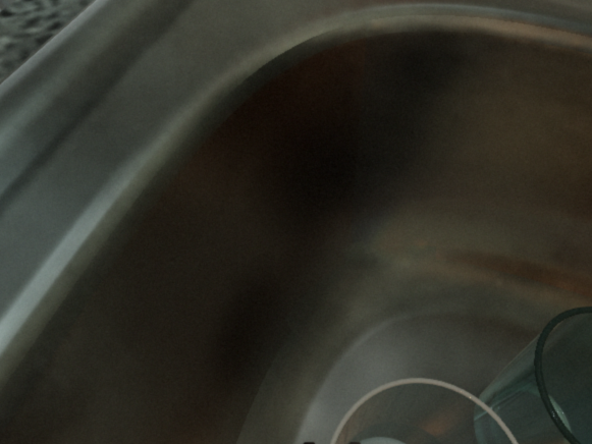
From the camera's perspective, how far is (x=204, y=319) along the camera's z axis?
18.3cm

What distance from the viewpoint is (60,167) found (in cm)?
12.9

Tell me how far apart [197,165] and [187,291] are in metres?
0.047

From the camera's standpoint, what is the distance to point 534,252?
0.917 ft

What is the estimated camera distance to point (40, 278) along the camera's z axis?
0.109 meters

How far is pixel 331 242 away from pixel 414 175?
0.064 m

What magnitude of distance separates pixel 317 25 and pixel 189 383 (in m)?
0.154

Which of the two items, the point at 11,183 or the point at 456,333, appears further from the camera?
the point at 456,333

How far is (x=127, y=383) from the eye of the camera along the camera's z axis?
140mm

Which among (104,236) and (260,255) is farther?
(260,255)

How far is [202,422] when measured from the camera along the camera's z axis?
20.5 cm

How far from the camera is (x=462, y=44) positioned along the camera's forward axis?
0.665 ft

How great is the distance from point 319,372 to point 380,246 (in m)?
0.088

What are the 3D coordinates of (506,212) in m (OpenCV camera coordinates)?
(0.134, -0.006, 0.268)

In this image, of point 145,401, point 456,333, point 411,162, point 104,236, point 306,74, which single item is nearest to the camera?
point 104,236

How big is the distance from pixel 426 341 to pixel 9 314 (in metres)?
0.231

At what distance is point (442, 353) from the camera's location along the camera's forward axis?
268mm

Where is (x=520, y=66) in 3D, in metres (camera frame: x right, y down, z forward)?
(0.108, -0.074, 0.207)

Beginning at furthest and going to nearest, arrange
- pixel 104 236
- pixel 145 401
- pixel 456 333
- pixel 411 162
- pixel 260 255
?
1. pixel 456 333
2. pixel 411 162
3. pixel 260 255
4. pixel 145 401
5. pixel 104 236

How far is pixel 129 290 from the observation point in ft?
0.432

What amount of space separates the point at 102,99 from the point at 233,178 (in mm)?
51

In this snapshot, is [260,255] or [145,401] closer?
[145,401]

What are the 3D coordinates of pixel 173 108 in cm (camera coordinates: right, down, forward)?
(-3.8, -3.5, 14.6)
